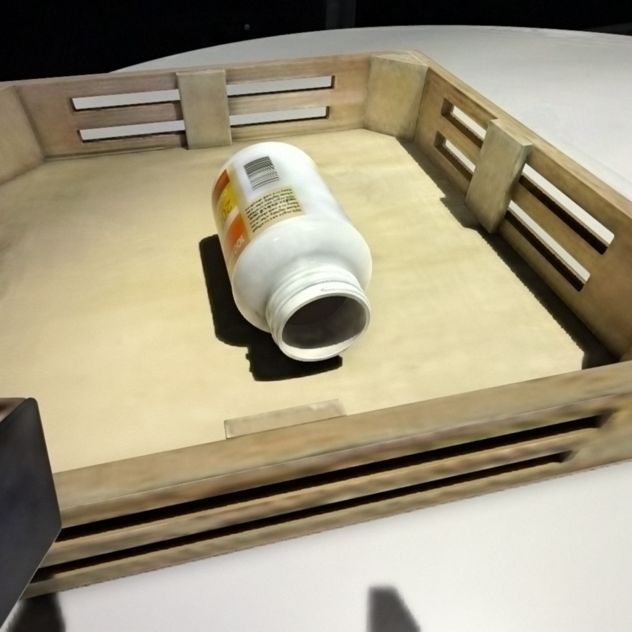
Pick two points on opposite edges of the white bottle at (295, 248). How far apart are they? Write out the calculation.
Physical span ≈ 5.2 cm
Edges: (232, 289), (347, 215)
Apparent span = √((347 − 232)² + (289 − 215)²) = 137 px
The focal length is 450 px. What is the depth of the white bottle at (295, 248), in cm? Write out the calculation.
Distance from the camera = focal length × physical span ÷ apparent span = 450 × 5.2 ÷ 137 = 17.1 cm
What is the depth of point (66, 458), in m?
0.156
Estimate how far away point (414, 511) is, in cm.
14.4
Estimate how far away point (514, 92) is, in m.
0.393
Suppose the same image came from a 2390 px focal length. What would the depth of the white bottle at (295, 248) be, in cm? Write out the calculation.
Distance from the camera = focal length × physical span ÷ apparent span = 2390 × 5.2 ÷ 137 = 90.7 cm
